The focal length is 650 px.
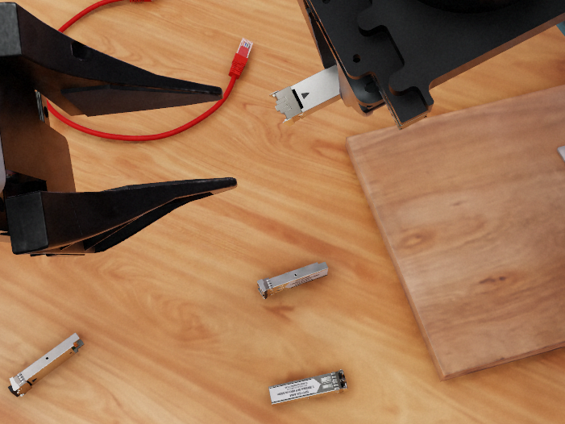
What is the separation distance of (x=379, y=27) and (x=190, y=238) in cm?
38.3

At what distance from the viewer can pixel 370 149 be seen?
569mm

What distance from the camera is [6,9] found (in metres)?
0.236

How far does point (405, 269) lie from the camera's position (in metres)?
0.508

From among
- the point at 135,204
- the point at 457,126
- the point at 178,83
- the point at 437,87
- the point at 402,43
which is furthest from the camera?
the point at 437,87

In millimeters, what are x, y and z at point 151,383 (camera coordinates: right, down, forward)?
(-97, 126, 483)

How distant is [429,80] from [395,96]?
1.1cm

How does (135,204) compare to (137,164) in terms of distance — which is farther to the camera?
(137,164)

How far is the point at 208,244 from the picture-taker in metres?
0.542

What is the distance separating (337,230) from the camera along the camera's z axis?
21.43 inches

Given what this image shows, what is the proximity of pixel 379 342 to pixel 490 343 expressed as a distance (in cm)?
8.0

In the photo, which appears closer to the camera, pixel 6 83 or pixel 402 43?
pixel 402 43

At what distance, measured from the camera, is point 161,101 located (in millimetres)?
323

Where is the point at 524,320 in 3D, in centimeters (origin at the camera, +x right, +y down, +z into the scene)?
(17.9, 8.0, 48.3)

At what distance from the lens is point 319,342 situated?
495 mm

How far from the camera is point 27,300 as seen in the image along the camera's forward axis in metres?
0.521

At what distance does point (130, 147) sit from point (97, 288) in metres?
0.141
